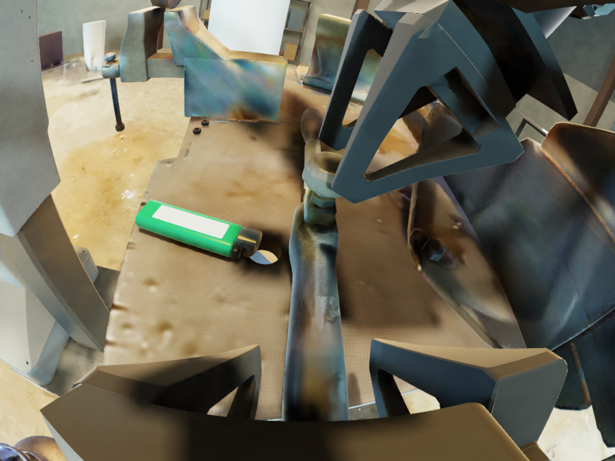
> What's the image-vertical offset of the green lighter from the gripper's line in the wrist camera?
up 4.8cm
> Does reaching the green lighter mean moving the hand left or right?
left
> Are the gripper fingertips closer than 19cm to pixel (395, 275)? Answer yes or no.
yes
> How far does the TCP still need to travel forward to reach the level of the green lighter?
roughly 5.8cm
